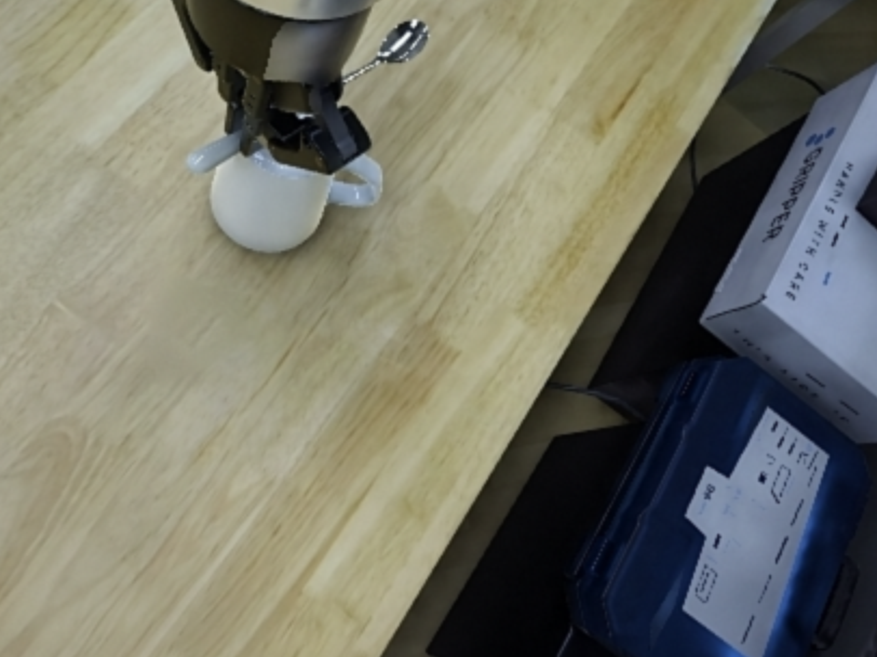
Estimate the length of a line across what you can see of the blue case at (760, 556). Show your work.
Physical size ≈ 30.8 cm
Endpoints: (615, 480), (848, 603)
Size in the image = √((848 - 615)² + (603 - 480)²) = 263 px
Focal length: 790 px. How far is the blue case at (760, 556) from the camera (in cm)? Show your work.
Depth = focal length · physical size / size in the image = 790 · 30.8 / 263 = 92.5 cm
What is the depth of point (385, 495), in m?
0.569
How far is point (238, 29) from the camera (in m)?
0.296
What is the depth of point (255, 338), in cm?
57.0
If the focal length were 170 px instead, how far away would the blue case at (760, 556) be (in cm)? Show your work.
Depth = focal length · physical size / size in the image = 170 · 30.8 / 263 = 19.9 cm
